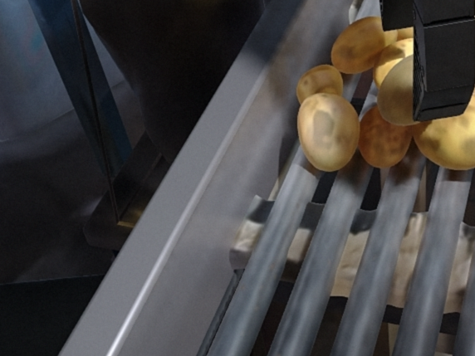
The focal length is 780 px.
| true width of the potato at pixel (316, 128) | 38mm. |
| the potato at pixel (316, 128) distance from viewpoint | 478mm. |
